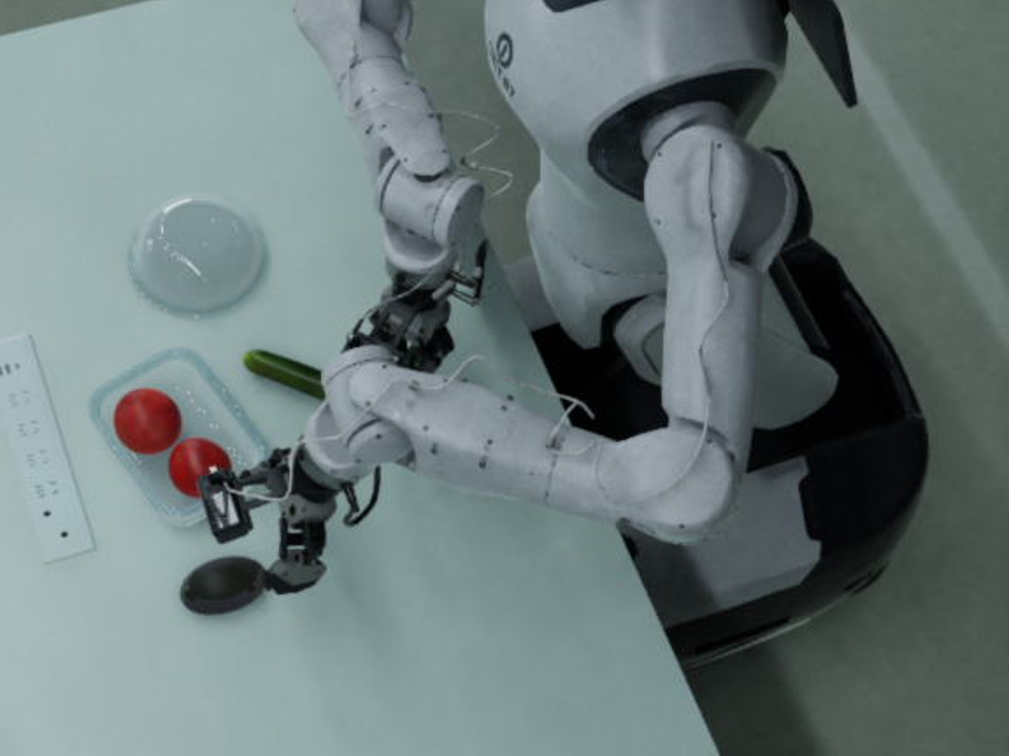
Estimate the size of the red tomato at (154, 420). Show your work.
Actual size ~ 7.7 cm
Edge pixels: (114, 420), (182, 420)
Apparent size = 182 - 114 = 68 px
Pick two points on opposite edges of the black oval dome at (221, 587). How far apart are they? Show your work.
Actual size ~ 6.1 cm
Edge pixels: (221, 558), (221, 613)
Apparent size = 613 - 558 = 55 px
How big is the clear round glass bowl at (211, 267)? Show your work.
Actual size ~ 15.4 cm
Edge pixels: (152, 303), (243, 212)
Apparent size = sqrt((243 - 152)**2 + (303 - 212)**2) = 129 px
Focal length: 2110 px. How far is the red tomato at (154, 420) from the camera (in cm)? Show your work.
Distance from the camera = focal length * actual size / apparent size = 2110 * 7.7 / 68 = 238.9 cm
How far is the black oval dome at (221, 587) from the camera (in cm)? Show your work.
Distance from the camera = focal length * actual size / apparent size = 2110 * 6.1 / 55 = 234.0 cm
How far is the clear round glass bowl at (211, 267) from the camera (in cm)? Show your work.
Distance from the camera = focal length * actual size / apparent size = 2110 * 15.4 / 129 = 251.9 cm
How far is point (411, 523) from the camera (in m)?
2.391
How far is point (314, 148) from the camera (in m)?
2.659
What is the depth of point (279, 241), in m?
2.582
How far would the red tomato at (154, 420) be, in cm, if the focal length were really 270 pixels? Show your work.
Distance from the camera = focal length * actual size / apparent size = 270 * 7.7 / 68 = 30.6 cm
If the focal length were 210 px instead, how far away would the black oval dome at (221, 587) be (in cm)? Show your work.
Distance from the camera = focal length * actual size / apparent size = 210 * 6.1 / 55 = 23.3 cm
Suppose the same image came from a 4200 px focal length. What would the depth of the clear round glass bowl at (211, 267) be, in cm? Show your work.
Distance from the camera = focal length * actual size / apparent size = 4200 * 15.4 / 129 = 501.4 cm
